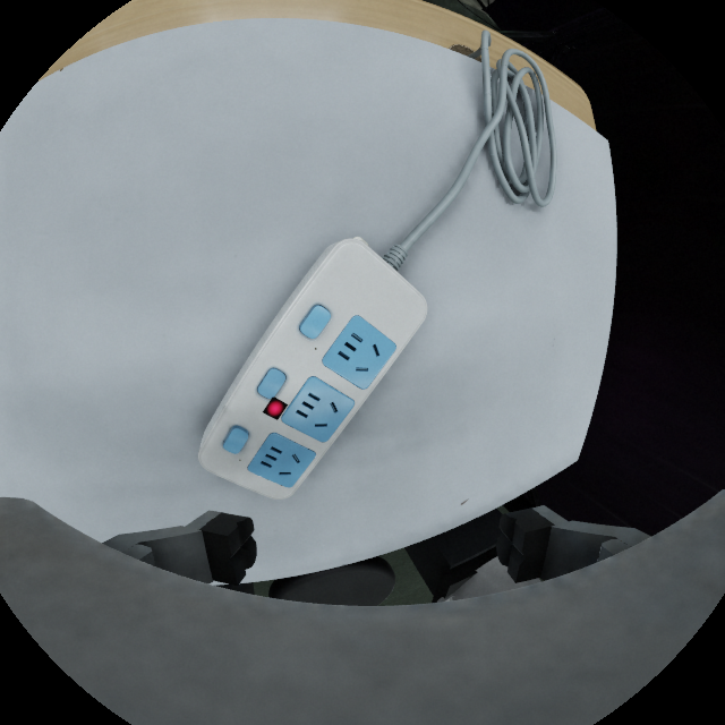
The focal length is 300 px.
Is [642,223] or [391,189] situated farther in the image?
[642,223]

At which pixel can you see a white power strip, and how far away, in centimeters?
[356,326], 16.5 centimeters

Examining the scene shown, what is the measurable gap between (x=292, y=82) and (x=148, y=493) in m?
0.321

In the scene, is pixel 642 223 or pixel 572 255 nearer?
pixel 572 255

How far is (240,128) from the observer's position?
0.432 feet

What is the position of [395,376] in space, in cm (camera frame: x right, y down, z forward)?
(2.5, 1.0, 21.8)

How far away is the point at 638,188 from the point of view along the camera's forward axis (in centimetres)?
59.2

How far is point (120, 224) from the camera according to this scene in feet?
0.411

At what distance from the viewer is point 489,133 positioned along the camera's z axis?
0.540 feet

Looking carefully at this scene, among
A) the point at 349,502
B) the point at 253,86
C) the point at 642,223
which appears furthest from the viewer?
the point at 642,223

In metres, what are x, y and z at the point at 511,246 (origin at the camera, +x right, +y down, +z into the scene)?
(0.128, -0.099, 0.218)

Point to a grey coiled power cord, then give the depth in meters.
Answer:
(494, 117), 0.159 meters

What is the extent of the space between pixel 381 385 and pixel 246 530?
0.154 meters

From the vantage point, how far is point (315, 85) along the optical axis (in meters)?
0.134

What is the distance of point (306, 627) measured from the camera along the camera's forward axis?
2.6 centimetres

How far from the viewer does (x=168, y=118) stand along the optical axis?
0.367 ft

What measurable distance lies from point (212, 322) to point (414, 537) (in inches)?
11.73

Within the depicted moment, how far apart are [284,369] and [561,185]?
12.43 inches

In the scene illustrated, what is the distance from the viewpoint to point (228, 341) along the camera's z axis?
0.564 feet
